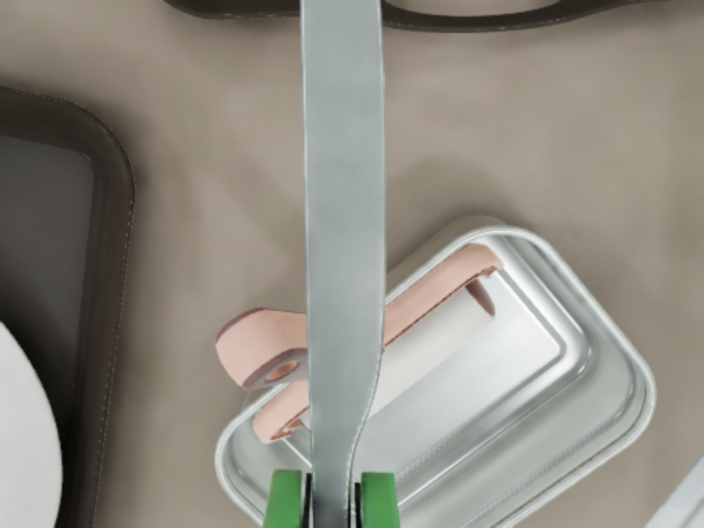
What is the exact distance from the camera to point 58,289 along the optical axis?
34.5 cm

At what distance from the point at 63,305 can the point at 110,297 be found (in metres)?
0.04

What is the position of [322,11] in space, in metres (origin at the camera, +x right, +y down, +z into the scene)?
(-0.005, -0.045, 0.122)

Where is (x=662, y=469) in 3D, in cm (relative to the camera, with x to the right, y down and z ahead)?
(17.4, 11.5, 38.3)

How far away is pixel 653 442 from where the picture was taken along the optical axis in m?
0.38

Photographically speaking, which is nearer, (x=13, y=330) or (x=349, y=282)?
(x=349, y=282)

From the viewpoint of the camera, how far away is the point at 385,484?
0.14 metres

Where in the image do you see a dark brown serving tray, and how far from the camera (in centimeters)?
[582, 7], 28.0 centimeters

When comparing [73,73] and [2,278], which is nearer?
[73,73]

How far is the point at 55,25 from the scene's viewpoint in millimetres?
312

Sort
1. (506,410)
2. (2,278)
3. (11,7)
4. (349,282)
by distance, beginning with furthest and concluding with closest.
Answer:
(506,410)
(2,278)
(11,7)
(349,282)

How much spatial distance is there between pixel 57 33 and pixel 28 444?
0.21 metres

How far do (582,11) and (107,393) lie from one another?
10.95 inches

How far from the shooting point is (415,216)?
0.34 m

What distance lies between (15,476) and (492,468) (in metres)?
0.25

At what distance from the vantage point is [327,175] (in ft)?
0.42

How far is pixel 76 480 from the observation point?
371 millimetres

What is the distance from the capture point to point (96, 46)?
31.4cm
